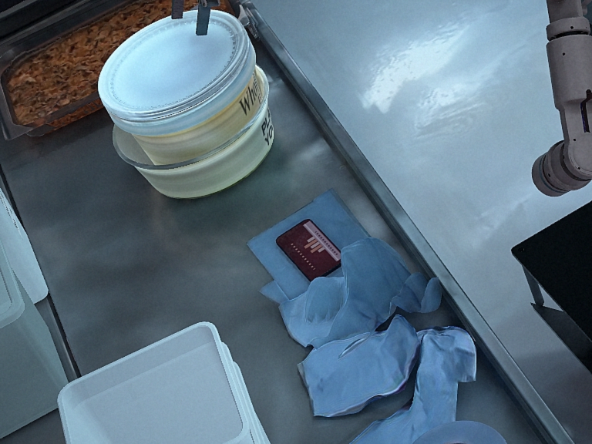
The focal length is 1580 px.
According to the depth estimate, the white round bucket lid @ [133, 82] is 2.83 m from the camera.
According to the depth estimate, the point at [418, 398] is 2.32 m from the camera.
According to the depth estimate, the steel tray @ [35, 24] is 3.39 m from the camera.
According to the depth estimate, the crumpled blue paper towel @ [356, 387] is 2.40 m from the camera.
